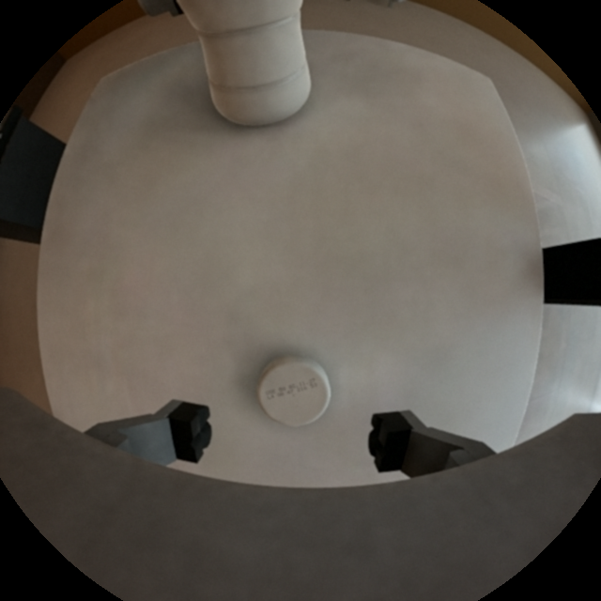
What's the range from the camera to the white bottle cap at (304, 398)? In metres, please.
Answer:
0.12 metres
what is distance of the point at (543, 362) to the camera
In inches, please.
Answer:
33 inches
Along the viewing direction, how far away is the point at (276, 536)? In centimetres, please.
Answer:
2 centimetres
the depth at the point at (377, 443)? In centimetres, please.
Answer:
7 centimetres
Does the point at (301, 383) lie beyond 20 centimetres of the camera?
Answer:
no
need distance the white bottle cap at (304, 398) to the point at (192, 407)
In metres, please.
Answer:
0.06 metres
